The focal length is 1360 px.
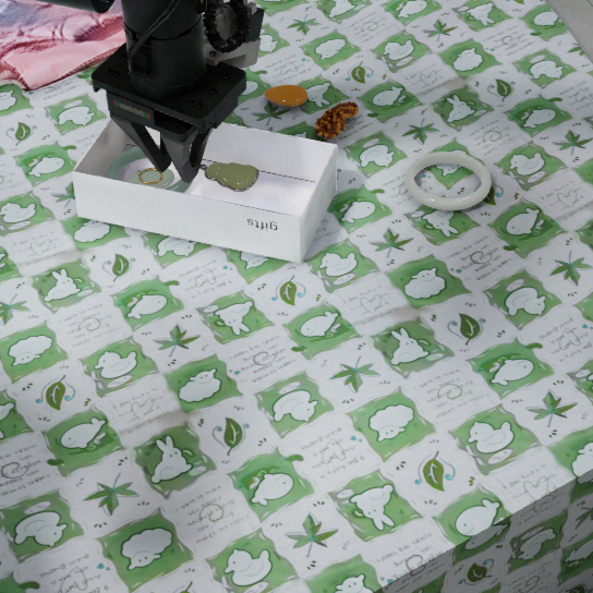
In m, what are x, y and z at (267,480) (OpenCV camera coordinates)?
(-0.019, 0.122, 0.900)

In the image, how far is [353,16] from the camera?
1.306 meters

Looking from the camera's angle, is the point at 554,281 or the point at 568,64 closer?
the point at 554,281

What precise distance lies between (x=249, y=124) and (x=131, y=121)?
0.181 metres

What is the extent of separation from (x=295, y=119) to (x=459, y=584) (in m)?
0.462

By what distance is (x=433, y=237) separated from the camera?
107.4cm

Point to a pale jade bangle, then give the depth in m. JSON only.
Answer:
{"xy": [410, 173], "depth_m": 1.112}

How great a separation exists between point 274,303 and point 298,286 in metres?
0.026

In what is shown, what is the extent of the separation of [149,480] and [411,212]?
1.088 ft

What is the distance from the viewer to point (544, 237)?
1.073 m

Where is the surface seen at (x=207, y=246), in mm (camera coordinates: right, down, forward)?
(-70, -39, 1071)

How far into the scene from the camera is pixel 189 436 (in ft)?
3.041

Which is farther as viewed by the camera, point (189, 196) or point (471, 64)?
point (471, 64)

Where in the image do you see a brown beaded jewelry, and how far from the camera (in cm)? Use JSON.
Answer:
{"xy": [329, 124], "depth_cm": 115.7}

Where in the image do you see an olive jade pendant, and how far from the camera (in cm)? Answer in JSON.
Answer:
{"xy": [225, 171], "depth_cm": 111.3}

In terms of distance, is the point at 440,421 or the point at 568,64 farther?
the point at 568,64

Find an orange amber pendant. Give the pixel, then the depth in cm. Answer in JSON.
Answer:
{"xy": [299, 95], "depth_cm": 119.6}

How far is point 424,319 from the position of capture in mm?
1007

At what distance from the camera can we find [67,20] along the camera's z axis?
1.268 m

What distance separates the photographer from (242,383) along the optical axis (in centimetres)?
96.3

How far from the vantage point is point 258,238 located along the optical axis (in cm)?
104.8
